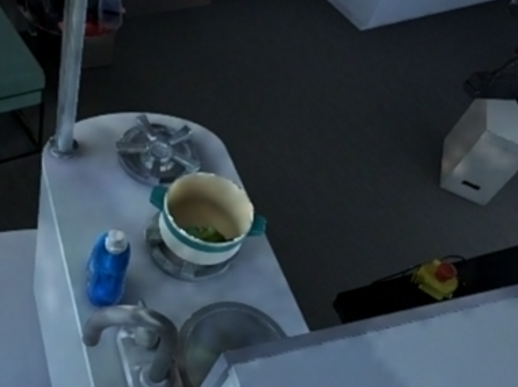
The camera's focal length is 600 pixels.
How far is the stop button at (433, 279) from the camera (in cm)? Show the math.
True span ≈ 9.1 cm
Edges: (414, 270), (453, 290)
Span in the image = √((453 - 414)² + (290 - 270)²) = 44 px
Depth = focal length · true span / span in the image = 600 · 9.1 / 44 = 124.1 cm
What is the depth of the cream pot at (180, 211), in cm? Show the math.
True span ≈ 13.1 cm
Edges: (161, 233), (250, 201)
Span in the image = √((250 - 161)² + (233 - 201)²) = 95 px
Depth = focal length · true span / span in the image = 600 · 13.1 / 95 = 82.7 cm
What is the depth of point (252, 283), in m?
0.851
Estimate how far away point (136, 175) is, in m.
0.906
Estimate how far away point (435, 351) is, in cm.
39.3
